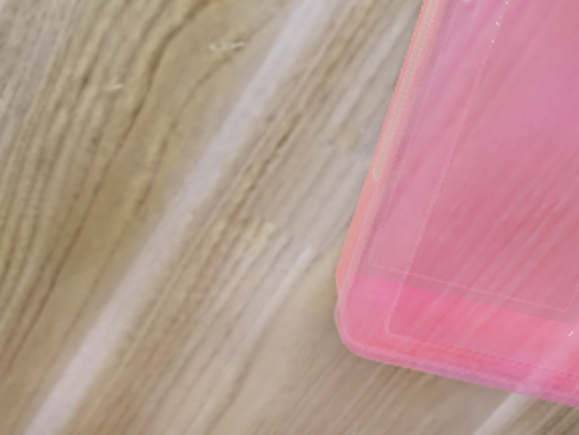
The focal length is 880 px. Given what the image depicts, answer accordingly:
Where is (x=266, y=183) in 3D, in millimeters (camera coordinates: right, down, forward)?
(-9, -14, 353)

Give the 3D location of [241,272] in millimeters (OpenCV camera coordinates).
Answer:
(-20, 23, 370)

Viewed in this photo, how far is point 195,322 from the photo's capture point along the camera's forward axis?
37.9cm

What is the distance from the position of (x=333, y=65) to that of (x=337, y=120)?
0.070ft

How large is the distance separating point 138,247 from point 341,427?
0.127 metres

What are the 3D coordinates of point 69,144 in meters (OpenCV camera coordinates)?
(-0.086, -0.028, 0.347)

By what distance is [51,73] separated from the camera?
0.336m

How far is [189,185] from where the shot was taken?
354mm

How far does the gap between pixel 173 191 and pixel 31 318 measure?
8.8 cm

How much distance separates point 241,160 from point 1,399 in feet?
0.529

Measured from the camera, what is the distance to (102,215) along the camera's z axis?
0.359 m

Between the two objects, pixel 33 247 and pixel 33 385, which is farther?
pixel 33 385

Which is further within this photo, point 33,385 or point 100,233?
point 33,385

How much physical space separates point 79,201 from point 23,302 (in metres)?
0.055

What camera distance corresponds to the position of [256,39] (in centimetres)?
33.1

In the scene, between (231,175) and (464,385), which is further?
(464,385)

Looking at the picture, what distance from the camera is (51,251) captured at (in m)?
0.366

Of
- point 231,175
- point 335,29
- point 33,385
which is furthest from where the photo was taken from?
point 33,385

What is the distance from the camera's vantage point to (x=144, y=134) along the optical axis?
13.59 inches

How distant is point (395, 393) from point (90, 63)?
19.4cm

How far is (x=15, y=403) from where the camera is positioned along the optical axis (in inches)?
15.62

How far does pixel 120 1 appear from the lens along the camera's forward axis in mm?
325

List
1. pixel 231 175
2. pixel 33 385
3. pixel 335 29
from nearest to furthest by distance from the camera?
pixel 335 29 < pixel 231 175 < pixel 33 385
